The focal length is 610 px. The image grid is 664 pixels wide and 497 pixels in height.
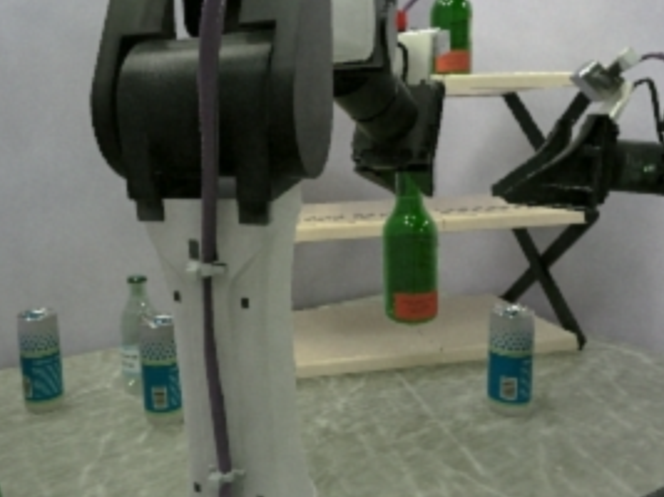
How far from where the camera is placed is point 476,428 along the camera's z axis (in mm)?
781

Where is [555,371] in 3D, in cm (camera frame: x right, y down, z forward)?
(32.4, 18.1, 96.3)

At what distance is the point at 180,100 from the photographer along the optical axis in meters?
0.234

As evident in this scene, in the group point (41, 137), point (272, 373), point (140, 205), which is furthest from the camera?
point (41, 137)

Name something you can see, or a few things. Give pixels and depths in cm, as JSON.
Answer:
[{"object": "green glass bottle", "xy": [411, 284], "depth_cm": 67.9}, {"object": "silver blue can", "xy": [50, 393], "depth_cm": 78.0}]

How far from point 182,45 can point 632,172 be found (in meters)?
0.577

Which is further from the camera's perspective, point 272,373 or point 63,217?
point 63,217

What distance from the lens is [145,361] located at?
29.12 inches

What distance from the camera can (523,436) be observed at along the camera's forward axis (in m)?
0.767

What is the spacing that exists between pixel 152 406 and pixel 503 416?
0.444 metres

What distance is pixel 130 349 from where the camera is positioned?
2.693 feet

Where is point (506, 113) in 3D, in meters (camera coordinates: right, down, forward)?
(0.337, -0.270, 1.253)

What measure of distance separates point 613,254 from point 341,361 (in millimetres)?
531

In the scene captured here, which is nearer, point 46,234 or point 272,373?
point 272,373

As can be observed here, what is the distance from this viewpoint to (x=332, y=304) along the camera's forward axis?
1.296 m

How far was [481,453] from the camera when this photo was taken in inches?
28.51

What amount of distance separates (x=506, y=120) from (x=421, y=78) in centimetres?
68.9

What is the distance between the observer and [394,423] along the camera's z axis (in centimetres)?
78.7
